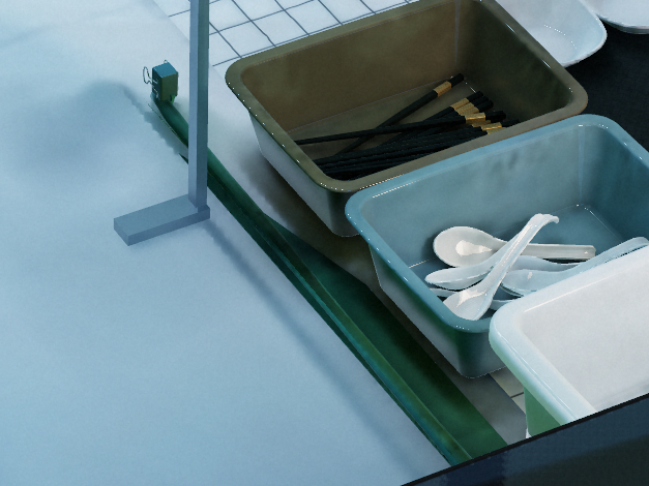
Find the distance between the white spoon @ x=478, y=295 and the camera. approximately 399 centimeters
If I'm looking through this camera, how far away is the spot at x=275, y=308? approximately 400 centimeters
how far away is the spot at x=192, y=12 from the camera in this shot approximately 396 centimeters
